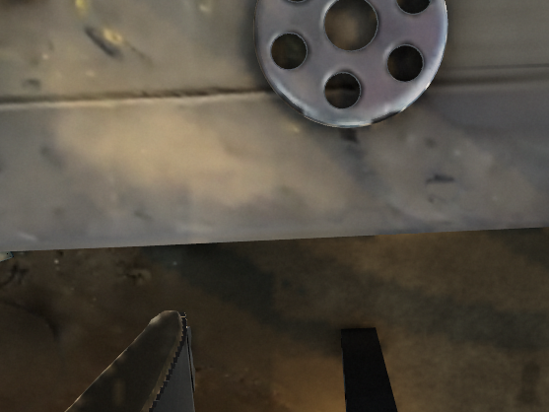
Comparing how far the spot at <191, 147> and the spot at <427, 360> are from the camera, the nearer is the spot at <191, 147>.
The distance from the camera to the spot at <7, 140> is 38.9 cm.
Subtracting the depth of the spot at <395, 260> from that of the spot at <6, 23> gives -56.8 cm.
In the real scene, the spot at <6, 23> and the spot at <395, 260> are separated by 67.6 cm, point to point.
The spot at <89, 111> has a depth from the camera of 38.4 cm.
